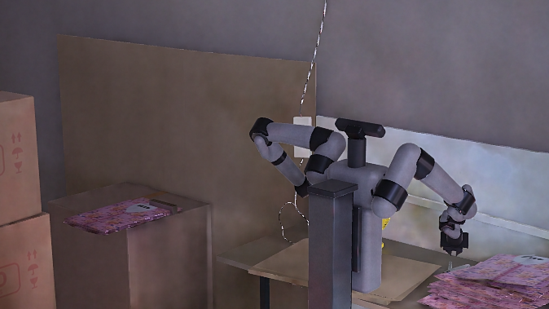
What's the camera's distance to the spot at pixel 480,192? [m] roughly 3.71 m
What distance separates the spot at pixel 360,128 from the camera? [m] roughly 3.06 m
What's the camera's distance to the spot at pixel 25,175? [m] roughly 3.65 m
Could you estimate how far the spot at pixel 475,169 is from the camera? [m] roughly 3.71 m
I need to know if the spot at pixel 479,72 is closer than 7 m to the camera. yes
